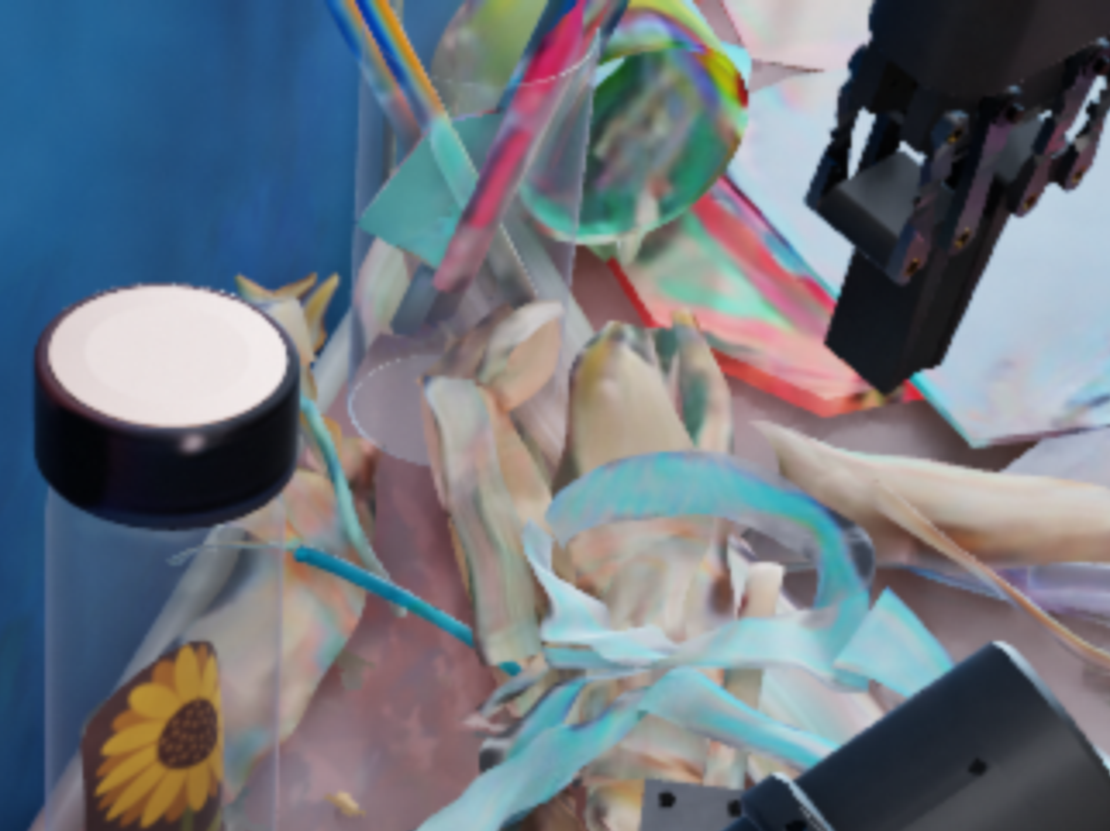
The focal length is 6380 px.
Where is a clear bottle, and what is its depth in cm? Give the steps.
Pixel: (167, 632)
Edges: (45, 750), (278, 756)
Size in the image = sqrt((278 - 45)^2 + (756 - 750)^2) = 233 px
Real size ≈ 6.0 cm
Distance from the camera = focal length * real size / size in the image = 6380 * 6.0 / 233 = 164.3 cm
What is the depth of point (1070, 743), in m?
1.211
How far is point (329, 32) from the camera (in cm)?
187.7
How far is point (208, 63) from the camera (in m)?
1.754
